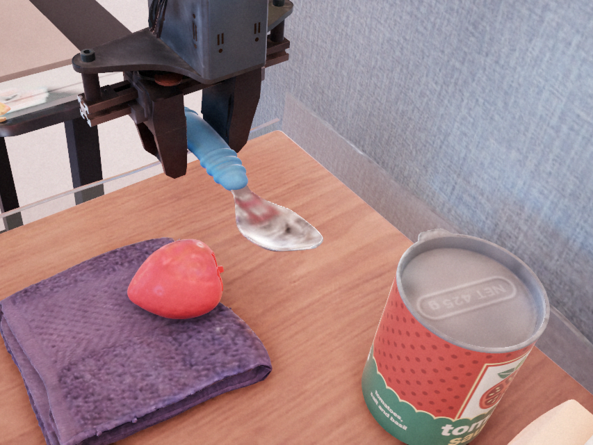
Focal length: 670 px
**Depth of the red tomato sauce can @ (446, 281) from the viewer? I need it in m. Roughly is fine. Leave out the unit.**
0.30

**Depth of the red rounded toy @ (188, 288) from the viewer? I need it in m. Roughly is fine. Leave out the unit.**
0.31

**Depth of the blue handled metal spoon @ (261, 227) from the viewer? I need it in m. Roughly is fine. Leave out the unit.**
0.29

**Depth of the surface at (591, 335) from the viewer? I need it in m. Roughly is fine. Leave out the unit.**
0.40

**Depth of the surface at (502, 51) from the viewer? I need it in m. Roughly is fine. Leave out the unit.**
0.41

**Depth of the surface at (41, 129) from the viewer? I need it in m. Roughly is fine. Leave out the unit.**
1.60

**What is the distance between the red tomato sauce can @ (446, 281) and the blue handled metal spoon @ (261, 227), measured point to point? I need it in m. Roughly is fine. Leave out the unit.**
0.09

